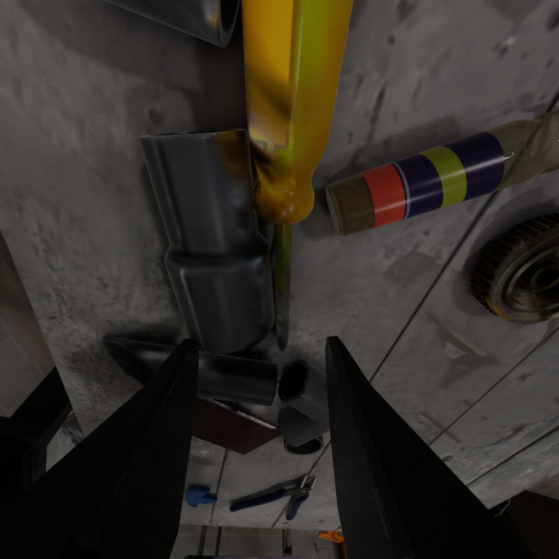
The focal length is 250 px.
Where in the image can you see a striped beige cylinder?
(522, 151)

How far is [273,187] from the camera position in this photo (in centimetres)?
7.7

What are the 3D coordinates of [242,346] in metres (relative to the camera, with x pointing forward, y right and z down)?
(0.106, -0.015, 0.028)

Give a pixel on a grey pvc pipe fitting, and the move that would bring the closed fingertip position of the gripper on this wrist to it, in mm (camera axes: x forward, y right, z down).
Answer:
(301, 379), offset (66, 22, 34)

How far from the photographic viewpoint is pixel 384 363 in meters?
0.176

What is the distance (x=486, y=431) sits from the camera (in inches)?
9.00

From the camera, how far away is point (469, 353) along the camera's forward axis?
17.2 cm

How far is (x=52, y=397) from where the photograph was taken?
32.1 centimetres

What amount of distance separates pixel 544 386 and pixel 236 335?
0.805ft

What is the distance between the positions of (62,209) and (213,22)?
4.03 inches

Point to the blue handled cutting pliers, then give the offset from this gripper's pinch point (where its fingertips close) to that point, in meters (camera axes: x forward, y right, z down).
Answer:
(303,490), offset (0.160, 0.032, 0.190)

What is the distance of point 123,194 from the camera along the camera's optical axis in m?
0.112

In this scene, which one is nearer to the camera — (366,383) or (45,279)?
(366,383)

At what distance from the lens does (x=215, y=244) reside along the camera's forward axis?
0.276 feet

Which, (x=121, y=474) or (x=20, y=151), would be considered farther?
(x=20, y=151)

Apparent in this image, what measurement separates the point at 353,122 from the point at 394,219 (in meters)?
0.041

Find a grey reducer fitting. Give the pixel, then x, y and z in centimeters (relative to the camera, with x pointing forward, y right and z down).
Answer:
(211, 244), at (8.4, -2.3, -1.2)

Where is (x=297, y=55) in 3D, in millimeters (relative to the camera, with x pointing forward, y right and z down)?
(52, 4, -46)

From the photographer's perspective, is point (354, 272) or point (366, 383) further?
point (354, 272)

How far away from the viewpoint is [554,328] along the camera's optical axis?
0.526 ft

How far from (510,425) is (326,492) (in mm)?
207
